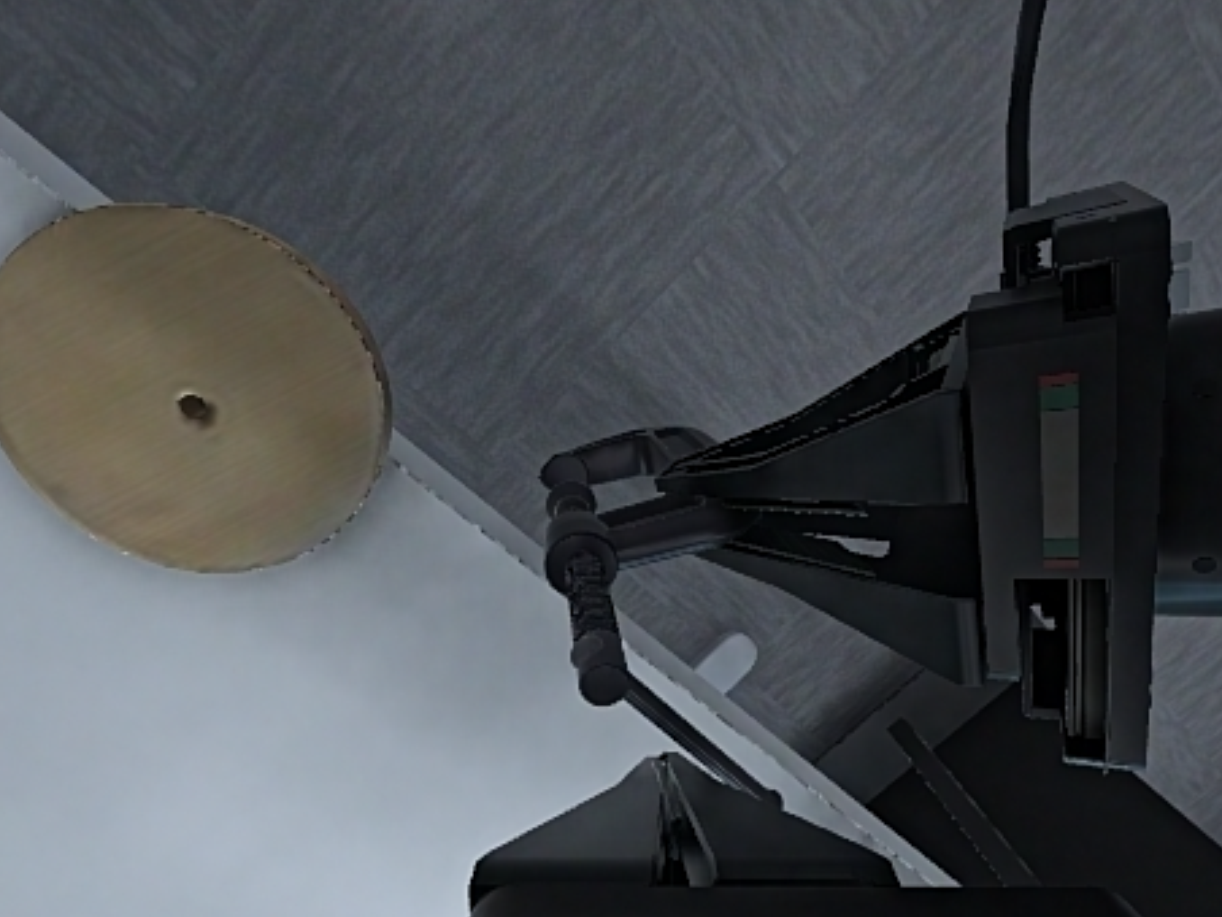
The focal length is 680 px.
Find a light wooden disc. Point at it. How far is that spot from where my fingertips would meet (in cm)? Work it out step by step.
Where the fingertips would meet: pixel (666, 792), depth ≈ 15.1 cm
Light wooden disc: pixel (52, 344), depth ≈ 16.0 cm
Ahead = object depth − fingertip depth = 16.0 − 15.1 = 0.9 cm
Right of the fingertips ≈ -14.3 cm
Down from the fingertips ≈ -10.1 cm
Straight-line distance = √(ahead² + right² + down²) = √(0.9² + (-14.3)² + (-10.1)²) = 17.5 cm
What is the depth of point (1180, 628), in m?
1.238
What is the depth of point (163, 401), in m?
0.168
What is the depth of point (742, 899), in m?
0.070
